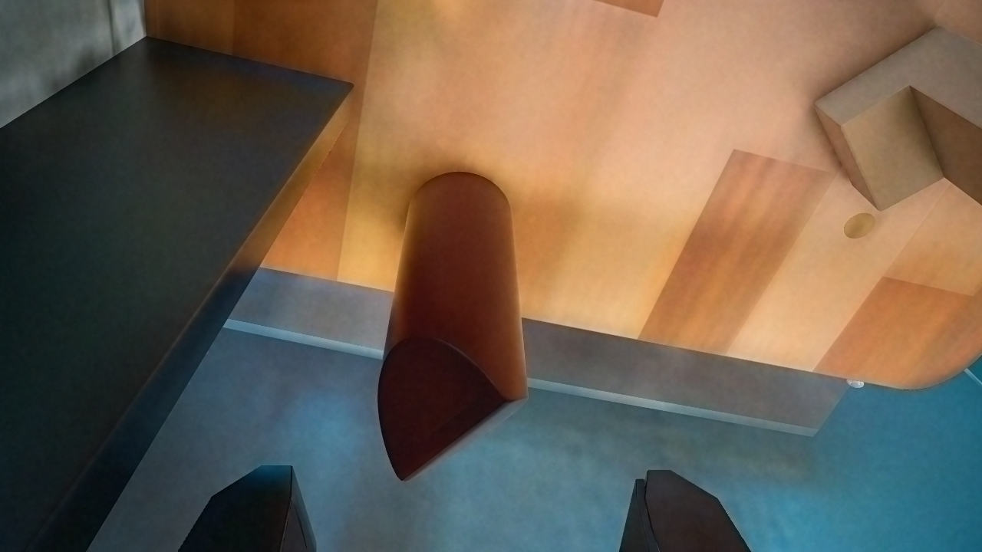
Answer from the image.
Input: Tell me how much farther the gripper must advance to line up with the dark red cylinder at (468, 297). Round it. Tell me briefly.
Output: The dark red cylinder at (468, 297): 3 cm.
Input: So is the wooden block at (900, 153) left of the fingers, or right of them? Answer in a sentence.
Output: I'd say right.
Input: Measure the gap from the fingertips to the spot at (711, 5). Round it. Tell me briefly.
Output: My estimate: 12 cm.
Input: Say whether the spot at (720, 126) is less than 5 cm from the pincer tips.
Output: no
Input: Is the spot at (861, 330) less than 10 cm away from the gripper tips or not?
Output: no
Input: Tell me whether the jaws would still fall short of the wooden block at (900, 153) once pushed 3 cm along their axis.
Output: yes
